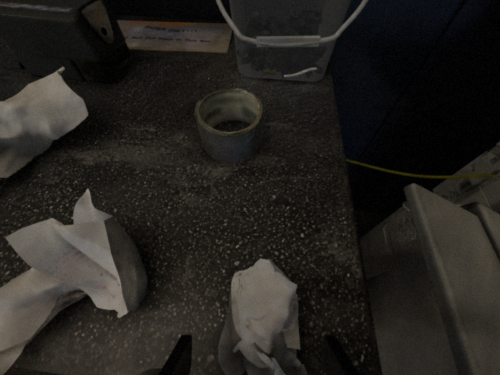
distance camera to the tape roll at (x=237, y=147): 25 cm
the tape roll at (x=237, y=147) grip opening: 8 cm
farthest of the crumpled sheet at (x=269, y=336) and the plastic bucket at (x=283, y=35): The plastic bucket
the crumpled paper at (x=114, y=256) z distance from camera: 16 cm
